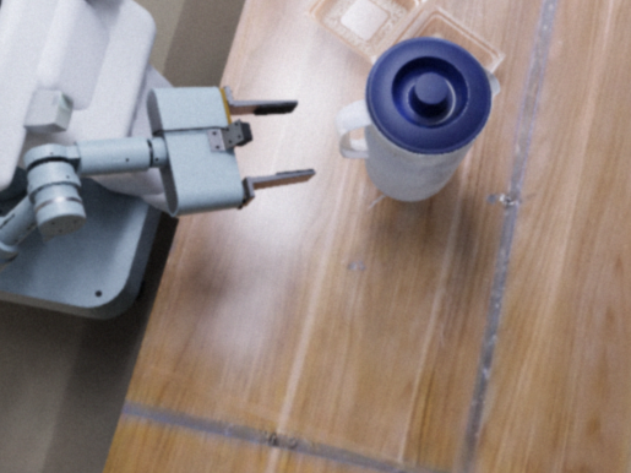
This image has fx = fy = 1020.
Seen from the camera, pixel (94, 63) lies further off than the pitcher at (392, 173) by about 0.3 m.
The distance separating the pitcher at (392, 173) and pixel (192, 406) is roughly 0.4 m.
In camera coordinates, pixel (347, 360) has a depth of 1.5 m.
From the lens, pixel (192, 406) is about 1.4 m away.
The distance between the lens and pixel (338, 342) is 1.5 m.
